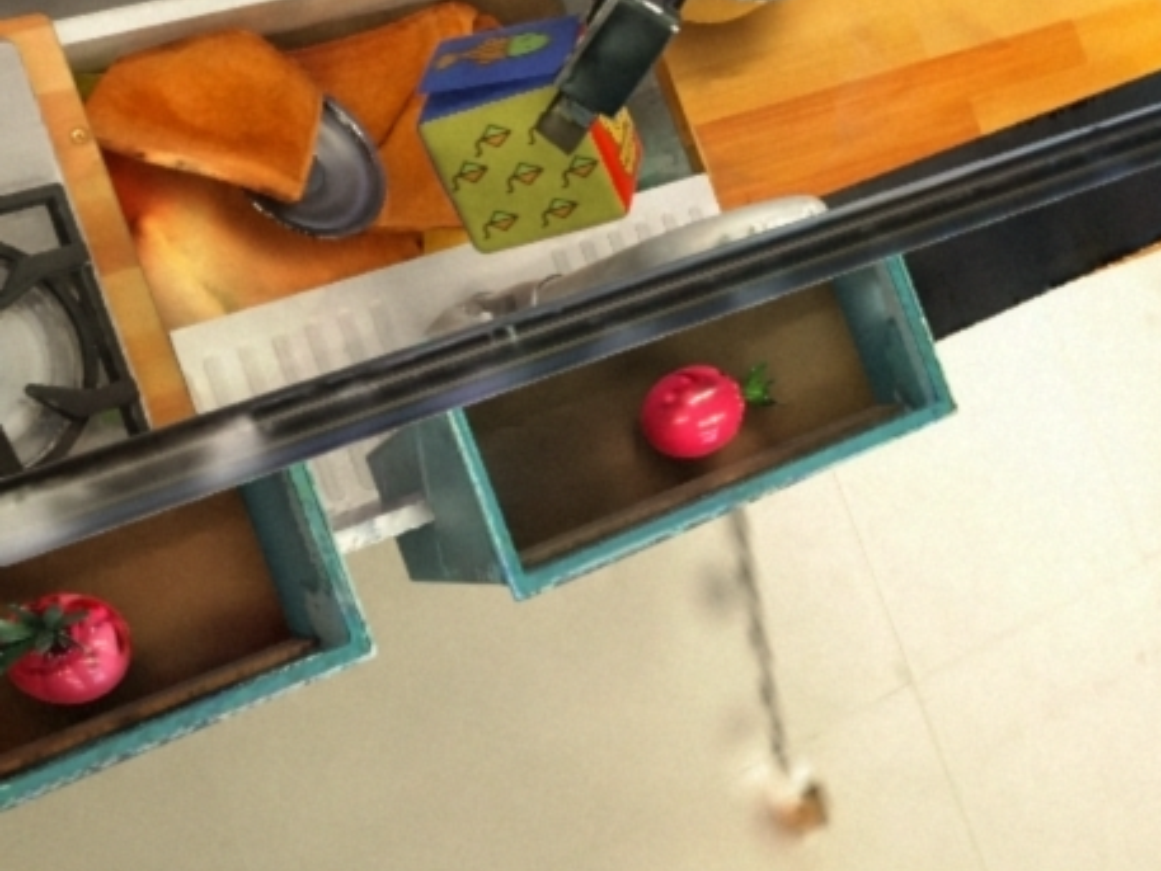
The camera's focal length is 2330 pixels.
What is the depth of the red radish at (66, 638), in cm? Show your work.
Actual size ≈ 4.1 cm
Edge pixels: (66, 594), (66, 703)
Size in pixels = 703 - 594 = 109 px
Depth = focal length · actual size / size in pixels = 2330 · 4.1 / 109 = 87.6 cm
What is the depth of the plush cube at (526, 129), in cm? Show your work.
Actual size ≈ 10.5 cm
Edge pixels: (500, 28), (554, 236)
Size in pixels = √((554 - 500)² + (236 - 28)²) = 215 px
Depth = focal length · actual size / size in pixels = 2330 · 10.5 / 215 = 113.8 cm
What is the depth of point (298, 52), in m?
1.244
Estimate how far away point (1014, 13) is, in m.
1.449
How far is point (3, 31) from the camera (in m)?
1.085
